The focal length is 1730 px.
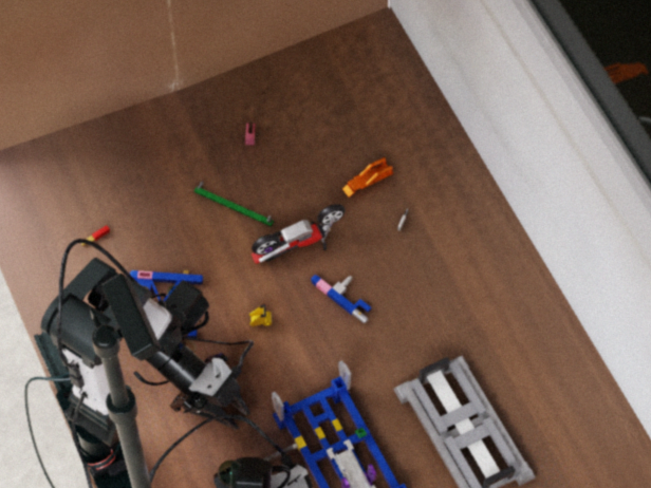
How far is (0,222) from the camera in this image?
9.348ft

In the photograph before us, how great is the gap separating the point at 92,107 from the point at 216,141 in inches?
8.45

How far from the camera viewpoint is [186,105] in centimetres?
296.3

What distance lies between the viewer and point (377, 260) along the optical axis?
283.1cm

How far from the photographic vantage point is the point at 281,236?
2848 mm

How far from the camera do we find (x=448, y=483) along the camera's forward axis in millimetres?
2655

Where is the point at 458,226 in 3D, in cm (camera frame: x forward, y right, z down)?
(286.4, 21.9, -2.9)

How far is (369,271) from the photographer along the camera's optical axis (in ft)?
9.255

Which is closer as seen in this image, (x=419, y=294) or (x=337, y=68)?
(x=419, y=294)

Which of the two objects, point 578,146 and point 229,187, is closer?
point 578,146

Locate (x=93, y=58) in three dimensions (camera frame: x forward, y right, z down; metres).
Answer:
(2.807, -0.375, -0.300)

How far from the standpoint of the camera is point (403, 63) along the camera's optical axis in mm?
3012

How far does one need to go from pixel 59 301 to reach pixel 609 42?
83.3 cm

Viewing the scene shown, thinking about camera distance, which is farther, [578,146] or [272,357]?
[272,357]

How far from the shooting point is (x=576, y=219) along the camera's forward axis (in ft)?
8.621

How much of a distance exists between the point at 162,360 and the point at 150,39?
55.3 centimetres

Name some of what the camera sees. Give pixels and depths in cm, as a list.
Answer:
- post [338, 298]: 278.3 cm
- brace [199, 191]: 287.7 cm
- motorbike [334, 213]: 278.8 cm

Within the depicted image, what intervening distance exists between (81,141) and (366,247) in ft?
1.695
